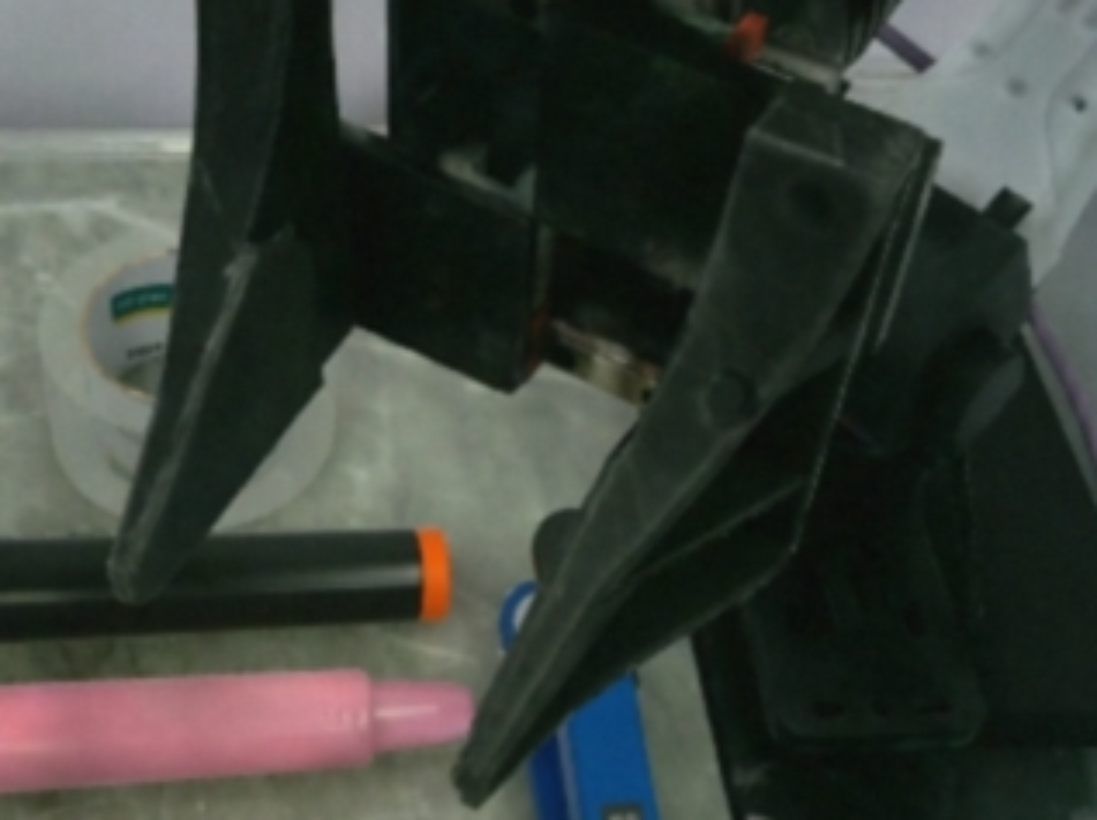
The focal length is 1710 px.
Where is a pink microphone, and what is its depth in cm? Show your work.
Location: (278, 738)
Edge pixels: (101, 681), (103, 785)
Span in pixels = √((103 - 101)² + (785 - 681)²) = 104 px
Real span ≈ 3.3 cm
Depth = focal length × real span / span in pixels = 1710 × 3.3 / 104 = 54.3 cm
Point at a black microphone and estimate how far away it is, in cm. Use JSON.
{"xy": [396, 579], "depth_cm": 58.5}
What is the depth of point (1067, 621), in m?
0.591
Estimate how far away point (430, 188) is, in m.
0.307
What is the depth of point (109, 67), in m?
0.807
